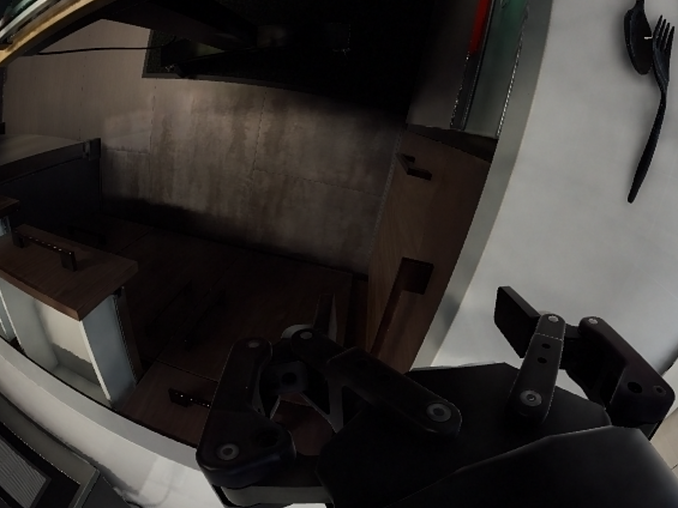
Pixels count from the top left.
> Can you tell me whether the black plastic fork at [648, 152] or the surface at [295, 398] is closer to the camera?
The black plastic fork at [648, 152]
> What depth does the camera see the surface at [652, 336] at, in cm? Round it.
20cm
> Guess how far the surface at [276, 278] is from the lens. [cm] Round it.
95cm
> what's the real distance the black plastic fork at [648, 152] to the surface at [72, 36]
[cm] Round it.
183cm
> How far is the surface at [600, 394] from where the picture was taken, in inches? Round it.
3in
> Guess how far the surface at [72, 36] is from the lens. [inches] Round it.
33in
